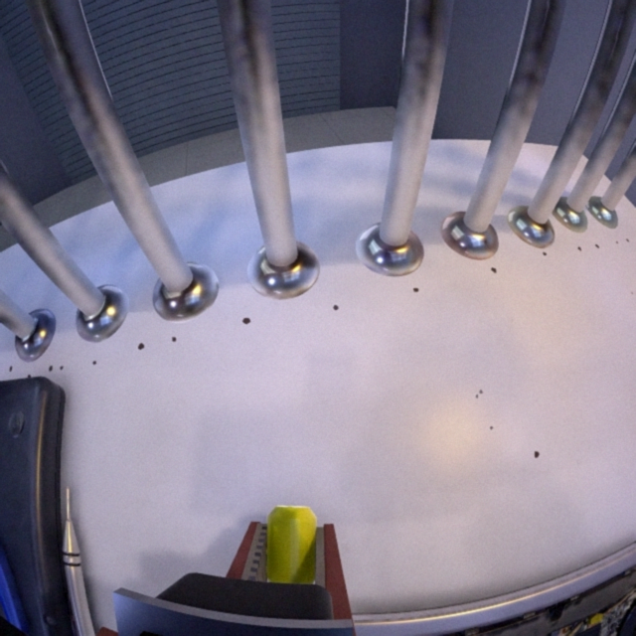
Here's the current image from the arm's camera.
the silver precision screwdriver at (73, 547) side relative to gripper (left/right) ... left
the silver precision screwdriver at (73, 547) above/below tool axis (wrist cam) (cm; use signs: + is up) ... -5
